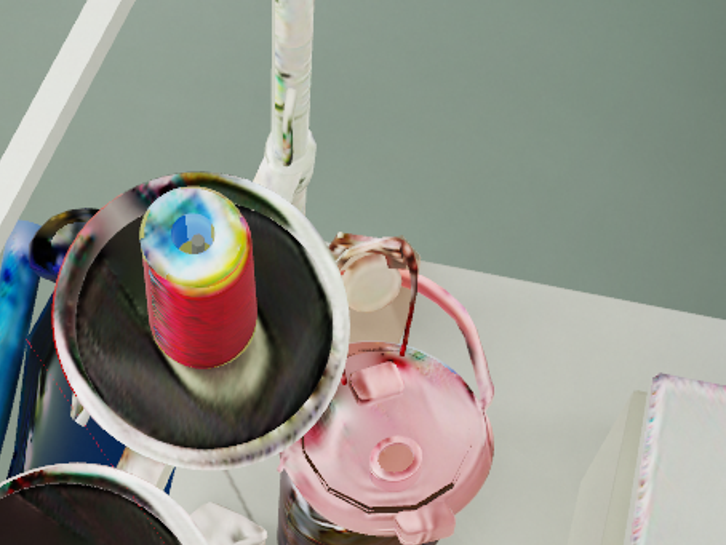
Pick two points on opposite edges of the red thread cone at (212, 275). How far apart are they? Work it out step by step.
Physical size ~ 4.2 cm
Edges: (145, 283), (253, 271)
Size in pixels = sqrt((253 - 145)**2 + (283 - 271)**2) = 109 px
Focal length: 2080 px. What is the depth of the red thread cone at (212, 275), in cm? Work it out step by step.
Depth = focal length * physical size / size in pixels = 2080 * 4.2 / 109 = 80.1 cm
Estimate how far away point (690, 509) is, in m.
0.903
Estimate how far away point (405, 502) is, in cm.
96.5
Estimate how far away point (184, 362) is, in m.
0.867
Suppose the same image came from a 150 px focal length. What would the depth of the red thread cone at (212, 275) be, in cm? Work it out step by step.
Depth = focal length * physical size / size in pixels = 150 * 4.2 / 109 = 5.8 cm
